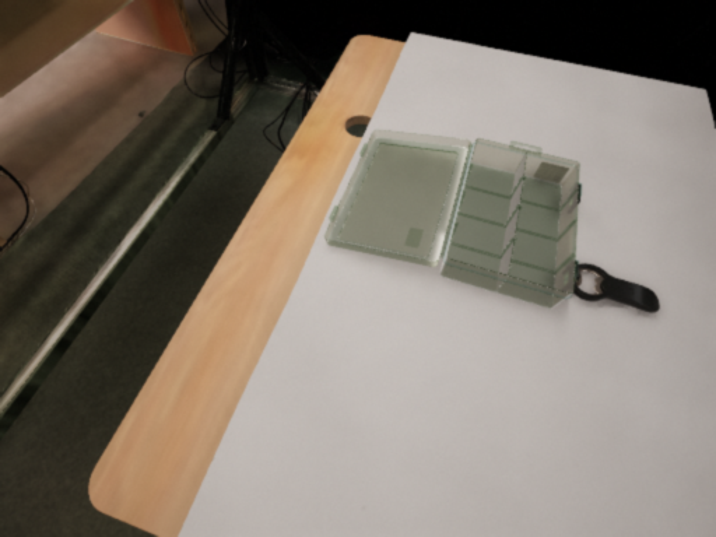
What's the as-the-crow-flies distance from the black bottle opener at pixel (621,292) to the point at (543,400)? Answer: approx. 15.4 centimeters
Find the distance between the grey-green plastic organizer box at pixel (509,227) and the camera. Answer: approx. 43.1 centimeters
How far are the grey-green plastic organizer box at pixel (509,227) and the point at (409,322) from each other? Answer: approx. 17.0 centimeters
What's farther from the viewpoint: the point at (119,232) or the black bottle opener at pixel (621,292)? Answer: the point at (119,232)
